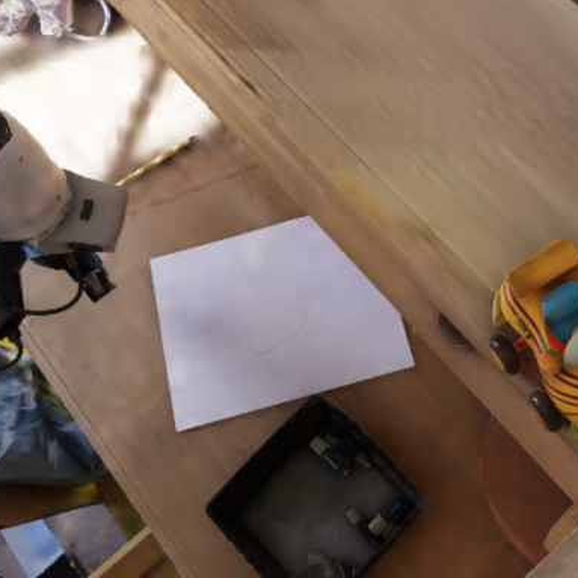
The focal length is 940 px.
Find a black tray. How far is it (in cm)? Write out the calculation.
Pixel: (279, 483)
Edges: (254, 570), (378, 446)
Apparent span = √((378 - 254)² + (570 - 446)²) = 175 px
True span ≈ 17.4 cm
Depth = focal length · true span / apparent span = 940 · 17.4 / 175 = 93.5 cm
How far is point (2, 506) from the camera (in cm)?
112.1
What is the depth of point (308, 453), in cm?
102.4
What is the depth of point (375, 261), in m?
0.714
